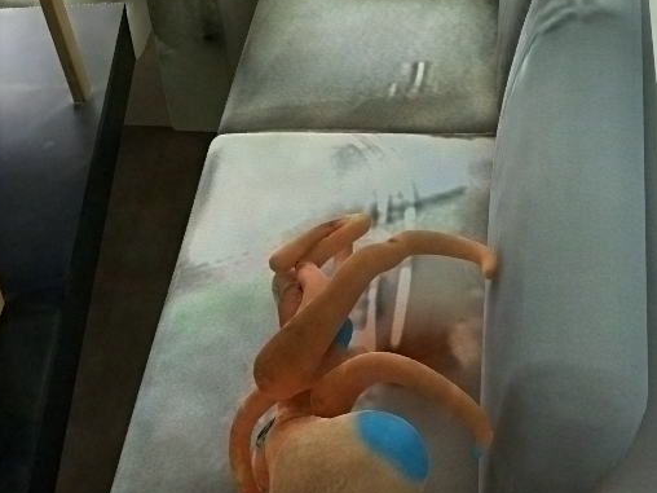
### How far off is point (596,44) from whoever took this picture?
around 1.71 m

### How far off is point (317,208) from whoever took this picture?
around 2.09 m

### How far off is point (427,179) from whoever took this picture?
around 2.11 m

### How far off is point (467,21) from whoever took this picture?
around 2.42 m

